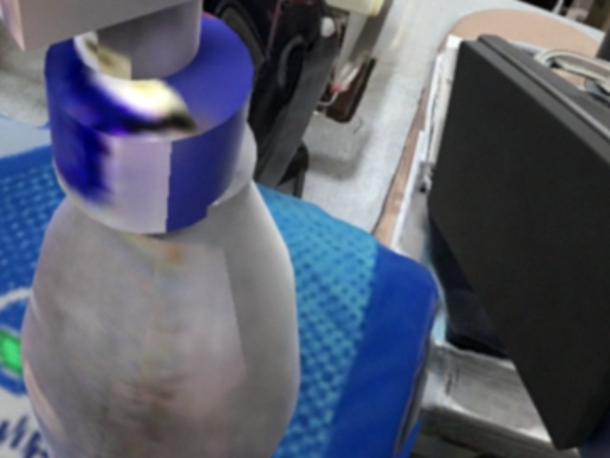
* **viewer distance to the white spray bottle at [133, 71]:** 78 mm
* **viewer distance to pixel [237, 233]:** 102 mm
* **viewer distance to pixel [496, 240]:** 82 mm
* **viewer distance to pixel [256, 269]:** 109 mm
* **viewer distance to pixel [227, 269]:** 103 mm
